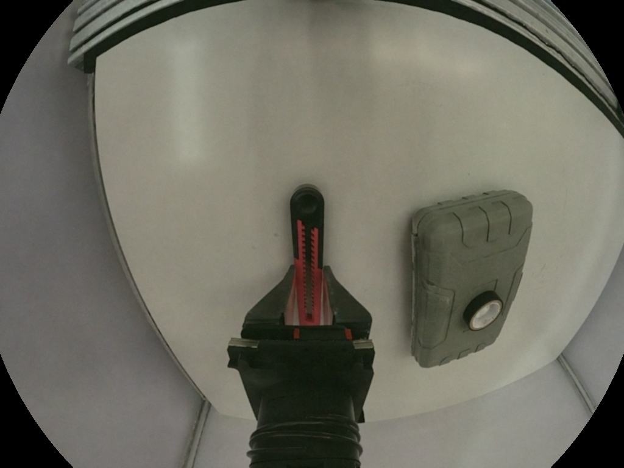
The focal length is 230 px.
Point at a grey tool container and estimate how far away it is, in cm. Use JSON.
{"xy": [446, 245], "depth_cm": 14.6}
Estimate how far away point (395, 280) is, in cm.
21.8
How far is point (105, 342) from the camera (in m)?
0.20
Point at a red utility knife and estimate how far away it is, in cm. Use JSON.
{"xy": [312, 201], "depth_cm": 16.3}
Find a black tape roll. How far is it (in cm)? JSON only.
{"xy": [476, 311], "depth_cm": 15.8}
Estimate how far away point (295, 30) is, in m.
0.12
